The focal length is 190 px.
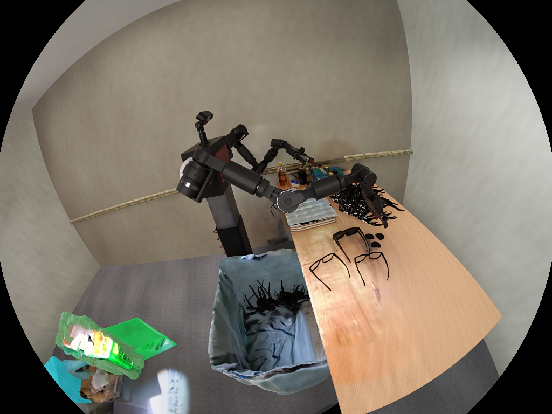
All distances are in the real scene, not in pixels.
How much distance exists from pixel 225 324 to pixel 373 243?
83.4cm

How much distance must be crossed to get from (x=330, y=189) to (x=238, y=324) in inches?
33.06

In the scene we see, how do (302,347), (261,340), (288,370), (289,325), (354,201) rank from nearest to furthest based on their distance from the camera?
(288,370) → (302,347) → (261,340) → (289,325) → (354,201)

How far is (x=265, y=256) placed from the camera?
3.396 ft

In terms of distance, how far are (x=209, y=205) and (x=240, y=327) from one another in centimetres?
73.2

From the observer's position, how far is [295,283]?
3.537 ft

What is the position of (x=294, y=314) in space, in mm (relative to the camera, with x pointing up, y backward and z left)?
(-612, -991, -103)

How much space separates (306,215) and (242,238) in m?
0.453

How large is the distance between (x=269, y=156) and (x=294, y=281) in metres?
0.888

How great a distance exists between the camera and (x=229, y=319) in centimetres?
84.7

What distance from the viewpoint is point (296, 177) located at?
69.63 inches

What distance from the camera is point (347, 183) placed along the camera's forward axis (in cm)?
69.2

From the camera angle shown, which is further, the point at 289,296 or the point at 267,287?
the point at 267,287

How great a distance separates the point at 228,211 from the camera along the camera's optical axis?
114.5 cm

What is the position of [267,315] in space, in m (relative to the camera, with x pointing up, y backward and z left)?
(-0.633, -1.009, 0.049)

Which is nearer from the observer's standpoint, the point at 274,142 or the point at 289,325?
the point at 289,325

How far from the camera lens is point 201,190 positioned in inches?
24.91

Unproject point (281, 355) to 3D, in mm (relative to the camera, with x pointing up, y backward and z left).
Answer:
(-761, -791, -26)

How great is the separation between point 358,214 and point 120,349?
1.921 m

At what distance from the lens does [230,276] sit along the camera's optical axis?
1.042 m

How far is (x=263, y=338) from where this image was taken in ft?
2.914

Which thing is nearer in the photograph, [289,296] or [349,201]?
[289,296]

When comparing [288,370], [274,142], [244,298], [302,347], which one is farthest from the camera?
[274,142]
